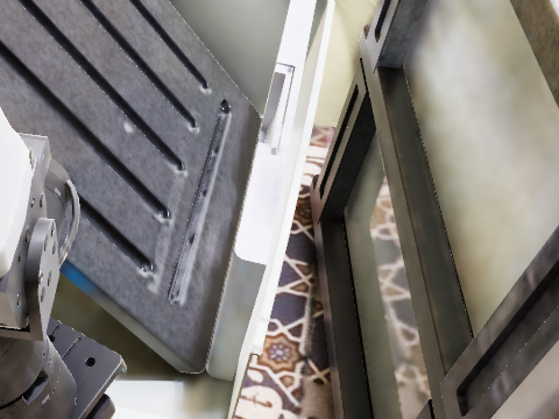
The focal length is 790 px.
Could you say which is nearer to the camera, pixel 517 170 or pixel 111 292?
pixel 517 170

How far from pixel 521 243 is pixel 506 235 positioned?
0.02 meters

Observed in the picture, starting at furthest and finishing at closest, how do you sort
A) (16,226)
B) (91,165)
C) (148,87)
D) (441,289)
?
1. (148,87)
2. (91,165)
3. (441,289)
4. (16,226)

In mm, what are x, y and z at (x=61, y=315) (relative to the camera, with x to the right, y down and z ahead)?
(-170, 83, 608)

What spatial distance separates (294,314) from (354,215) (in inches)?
3.84

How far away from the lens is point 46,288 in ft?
1.07

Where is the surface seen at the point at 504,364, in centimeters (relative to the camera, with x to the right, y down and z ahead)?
(10.0, 6.9, 35.7)

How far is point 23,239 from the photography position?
0.977ft

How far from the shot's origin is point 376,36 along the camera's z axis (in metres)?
0.58

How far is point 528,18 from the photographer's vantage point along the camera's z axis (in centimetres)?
35.0

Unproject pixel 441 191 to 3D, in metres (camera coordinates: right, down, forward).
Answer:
(0.099, -0.011, 0.488)

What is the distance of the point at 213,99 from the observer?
718mm

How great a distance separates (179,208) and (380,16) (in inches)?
8.34

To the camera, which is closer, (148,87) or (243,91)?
(148,87)

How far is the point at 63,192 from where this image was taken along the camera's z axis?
0.42 m

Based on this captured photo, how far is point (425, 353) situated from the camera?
17.19 inches

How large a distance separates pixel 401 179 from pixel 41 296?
0.845 ft

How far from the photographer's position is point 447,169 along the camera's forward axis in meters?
0.48

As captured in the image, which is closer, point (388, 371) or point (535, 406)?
point (535, 406)

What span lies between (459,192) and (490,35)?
3.54 inches

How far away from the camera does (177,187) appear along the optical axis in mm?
631

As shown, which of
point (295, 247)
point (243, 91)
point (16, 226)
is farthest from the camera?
point (243, 91)

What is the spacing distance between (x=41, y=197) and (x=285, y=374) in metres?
0.34
